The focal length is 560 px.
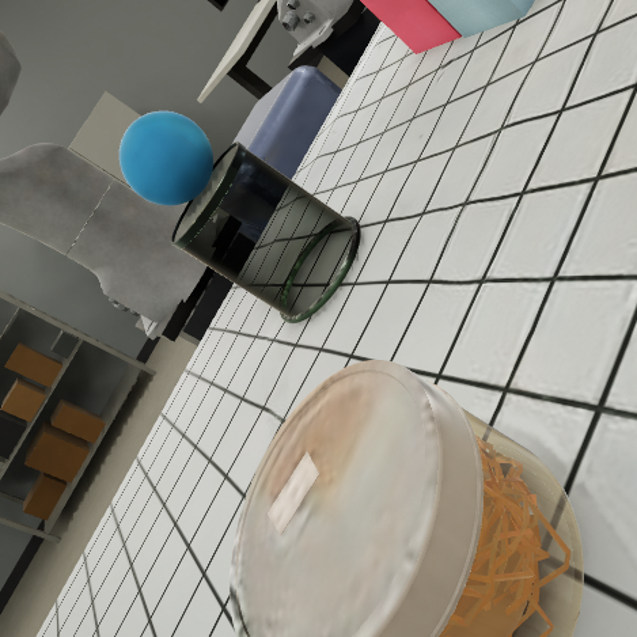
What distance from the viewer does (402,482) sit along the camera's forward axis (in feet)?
0.45

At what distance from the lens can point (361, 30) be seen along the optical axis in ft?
2.62

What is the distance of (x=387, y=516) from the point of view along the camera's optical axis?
0.13 metres

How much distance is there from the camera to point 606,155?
0.755ft

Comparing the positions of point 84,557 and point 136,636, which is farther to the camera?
point 84,557

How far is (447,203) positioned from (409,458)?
20.5cm

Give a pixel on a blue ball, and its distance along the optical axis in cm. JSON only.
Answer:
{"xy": [150, 147], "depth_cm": 34.8}

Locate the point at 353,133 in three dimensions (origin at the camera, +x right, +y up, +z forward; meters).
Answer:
(0.032, 0.168, 0.507)

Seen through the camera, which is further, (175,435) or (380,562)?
(175,435)

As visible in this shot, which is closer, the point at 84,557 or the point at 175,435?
the point at 175,435

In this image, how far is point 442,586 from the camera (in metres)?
0.12

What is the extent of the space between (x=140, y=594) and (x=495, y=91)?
1.293 ft

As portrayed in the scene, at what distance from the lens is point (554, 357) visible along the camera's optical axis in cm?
19.9

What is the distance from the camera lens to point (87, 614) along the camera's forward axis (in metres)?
0.43

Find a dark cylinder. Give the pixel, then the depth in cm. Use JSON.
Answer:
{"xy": [264, 247], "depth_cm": 35.0}

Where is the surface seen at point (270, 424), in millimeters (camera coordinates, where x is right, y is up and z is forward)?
(-30, -66, 348)

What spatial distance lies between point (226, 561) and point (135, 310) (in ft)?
1.45

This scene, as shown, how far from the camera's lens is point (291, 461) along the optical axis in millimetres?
182

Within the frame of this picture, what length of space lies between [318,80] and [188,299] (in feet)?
1.18
